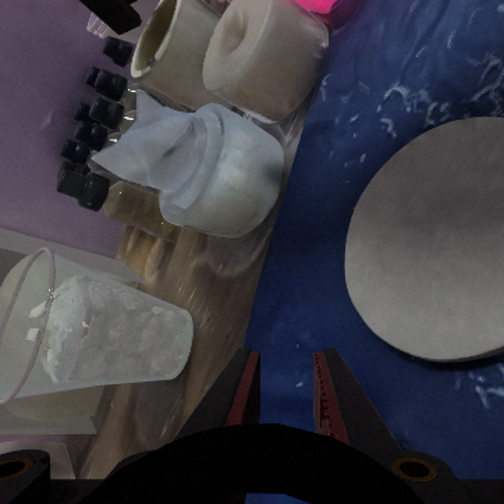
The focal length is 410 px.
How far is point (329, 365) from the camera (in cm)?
11.9
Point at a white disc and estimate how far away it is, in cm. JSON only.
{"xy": [455, 198], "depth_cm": 16.7}
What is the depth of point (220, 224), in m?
0.27
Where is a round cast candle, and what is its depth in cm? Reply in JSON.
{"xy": [242, 52], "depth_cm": 25.4}
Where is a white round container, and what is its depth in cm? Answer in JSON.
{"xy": [210, 183], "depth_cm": 24.3}
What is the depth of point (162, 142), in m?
0.26
